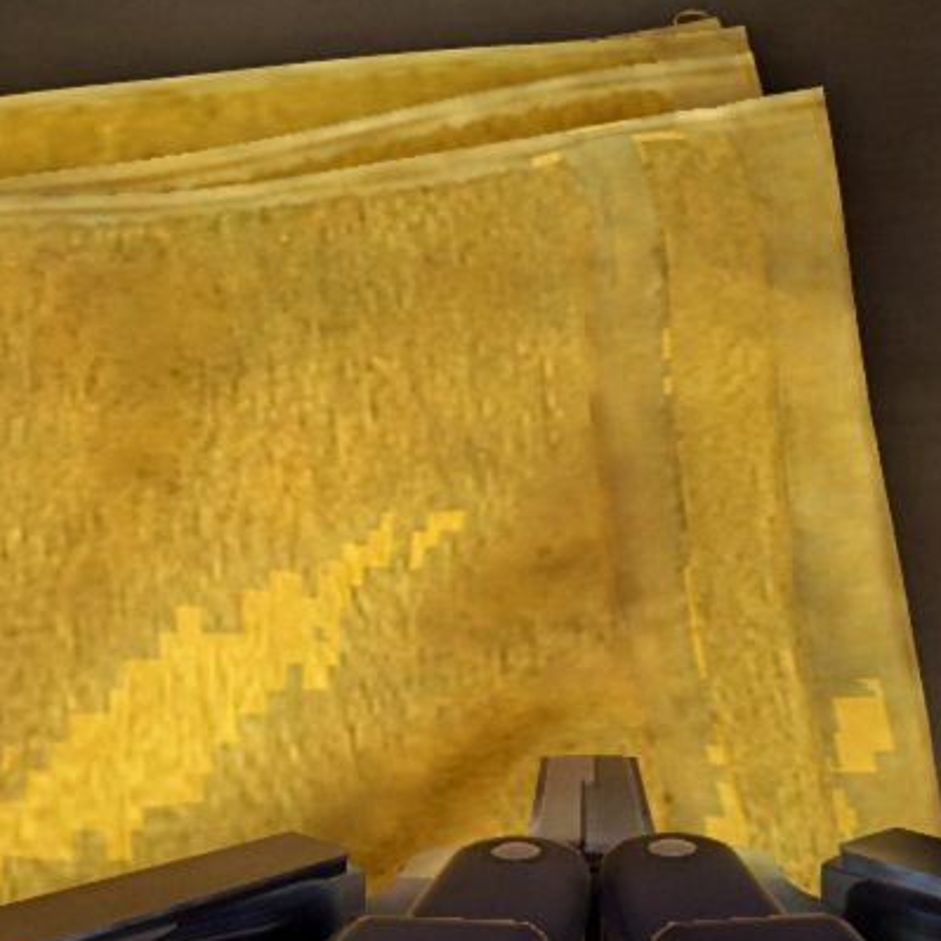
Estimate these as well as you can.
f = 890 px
What's the distance between the gripper's fingertips and the surface at (x=458, y=505)? Give it in inches. Answer in a sentence.

The distance separating the surface at (x=458, y=505) from the fingertips is 2.1 in.

Tool tip moves 2 in along its heading. Still short of the surface at (x=689, y=727) afterwards?

Nope

For a straight-on approach to the surface at (x=387, y=652), what lateral and vertical repositioning does the gripper need first? Give it in inches. Answer in a sentence.

Depth aside, aligning with the surface at (x=387, y=652) needs a move of 1.2 in left and 0.9 in up.

